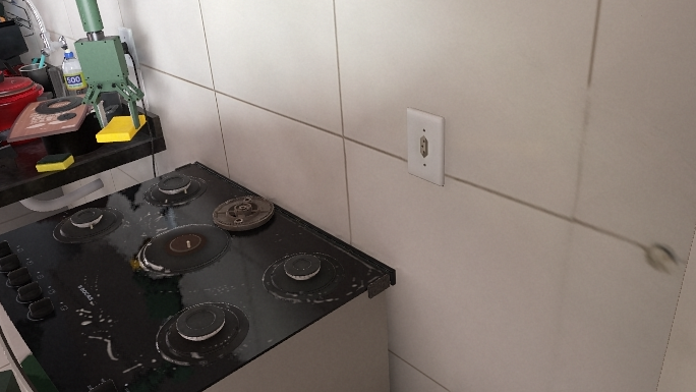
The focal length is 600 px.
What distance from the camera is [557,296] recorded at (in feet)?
2.978

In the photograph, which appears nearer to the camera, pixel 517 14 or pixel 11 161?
pixel 517 14

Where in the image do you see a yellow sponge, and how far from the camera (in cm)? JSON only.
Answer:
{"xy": [118, 127], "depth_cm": 143.2}

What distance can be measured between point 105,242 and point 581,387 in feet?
3.286

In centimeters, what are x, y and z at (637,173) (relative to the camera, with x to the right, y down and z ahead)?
(35.5, -2.8, 74.3)

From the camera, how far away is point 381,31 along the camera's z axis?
0.977m

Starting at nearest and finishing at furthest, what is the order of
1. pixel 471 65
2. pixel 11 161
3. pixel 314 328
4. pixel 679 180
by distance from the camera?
pixel 679 180, pixel 471 65, pixel 314 328, pixel 11 161

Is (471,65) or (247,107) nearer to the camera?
(471,65)

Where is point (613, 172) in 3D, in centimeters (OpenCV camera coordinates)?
(33.6, -3.0, 76.6)

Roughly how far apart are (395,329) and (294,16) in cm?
66.3

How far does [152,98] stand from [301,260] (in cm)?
88.6

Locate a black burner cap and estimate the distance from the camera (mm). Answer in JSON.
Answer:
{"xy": [201, 316], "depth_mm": 1040}

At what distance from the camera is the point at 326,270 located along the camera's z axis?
1.166 m

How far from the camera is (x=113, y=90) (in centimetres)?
139.1

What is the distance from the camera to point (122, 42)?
1.770 metres

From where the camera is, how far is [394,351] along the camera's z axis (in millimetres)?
1297

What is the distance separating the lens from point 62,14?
2.105m

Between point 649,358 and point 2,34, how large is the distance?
2.525 meters

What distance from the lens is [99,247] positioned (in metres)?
1.310

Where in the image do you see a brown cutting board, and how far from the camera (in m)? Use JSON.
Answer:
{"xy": [27, 124], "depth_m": 1.660}
